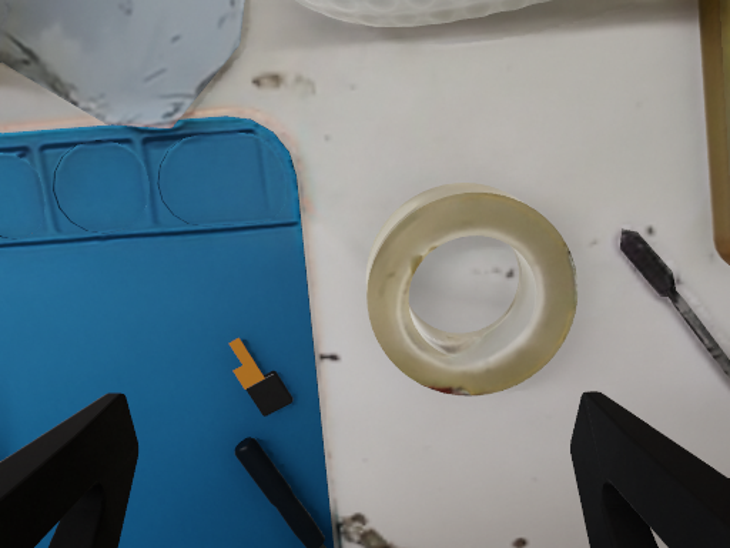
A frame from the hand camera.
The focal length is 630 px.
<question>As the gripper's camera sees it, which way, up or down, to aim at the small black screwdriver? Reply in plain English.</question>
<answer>For the jaws to point directly at the small black screwdriver, the camera frame direction is down.</answer>
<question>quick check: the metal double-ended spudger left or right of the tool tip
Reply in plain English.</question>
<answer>The lateral correction needed for the metal double-ended spudger is to the right.</answer>
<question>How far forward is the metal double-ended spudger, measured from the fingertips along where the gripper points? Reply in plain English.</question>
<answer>In the gripper's forward direction, the gap from the tips to the metal double-ended spudger measures 3.8 inches.</answer>
